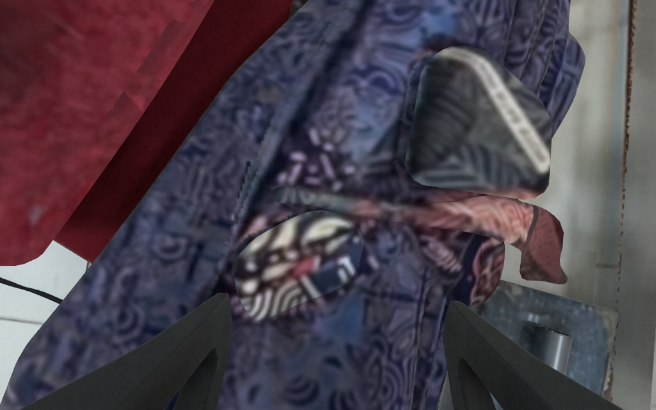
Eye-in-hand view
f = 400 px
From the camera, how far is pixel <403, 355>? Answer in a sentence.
That's 0.141 m.
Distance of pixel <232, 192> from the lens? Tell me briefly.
0.150 m or so.
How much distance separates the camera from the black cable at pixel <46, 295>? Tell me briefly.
Estimated at 1.005 m.
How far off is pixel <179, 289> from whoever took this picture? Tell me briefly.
Roughly 0.140 m from the viewpoint.
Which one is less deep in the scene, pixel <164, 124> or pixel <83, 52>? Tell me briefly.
Pixel <83, 52>, I think.
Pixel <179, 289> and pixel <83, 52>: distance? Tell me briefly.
Straight line: 0.091 m.
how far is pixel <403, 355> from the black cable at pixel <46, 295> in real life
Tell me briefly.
~1.144 m
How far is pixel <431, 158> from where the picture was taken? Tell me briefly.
0.130 m, roughly.
